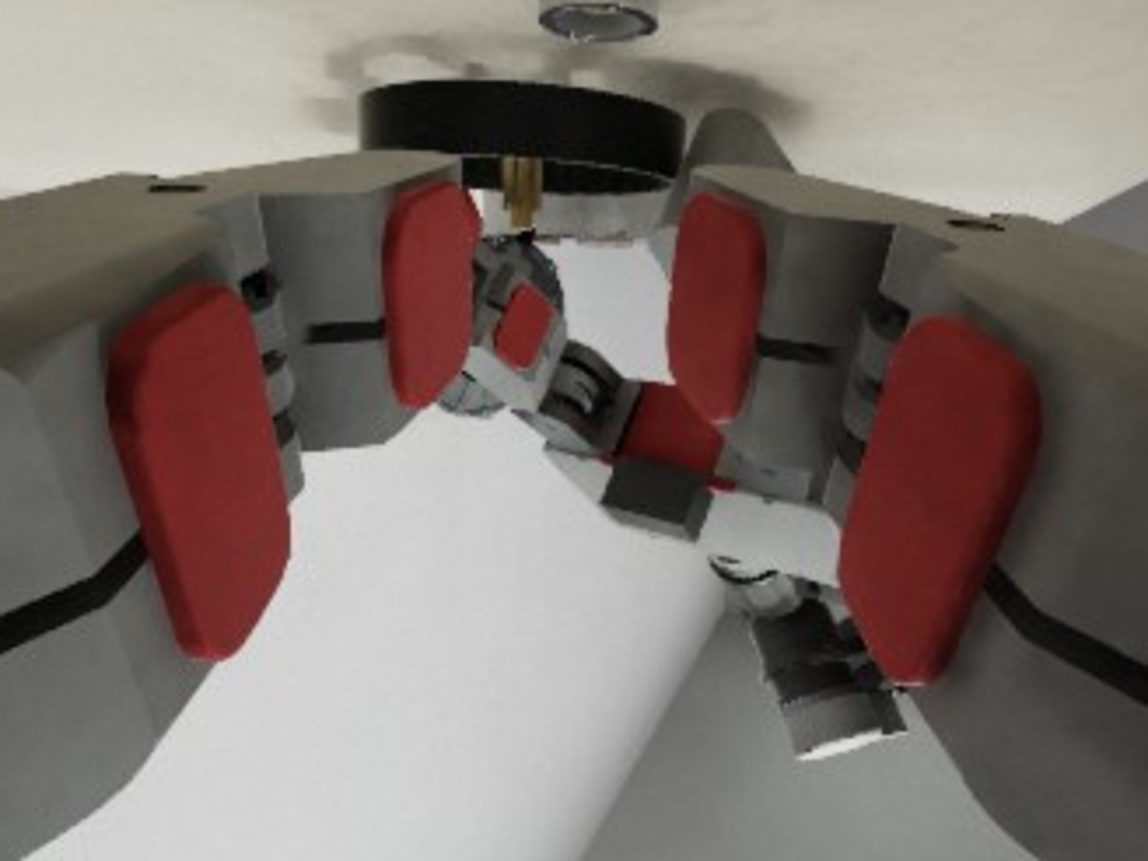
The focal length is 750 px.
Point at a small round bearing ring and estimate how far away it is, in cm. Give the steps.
Pixel: (579, 1)
Edge pixels: (539, 7), (661, 7)
Size in pixels = 661 − 539 = 122 px
Real size ≈ 2.0 cm
Depth = focal length × real size ÷ size in pixels = 750 × 2.0 ÷ 122 = 12.3 cm
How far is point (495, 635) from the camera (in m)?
1.683
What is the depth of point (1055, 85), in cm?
16.9
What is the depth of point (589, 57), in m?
0.167
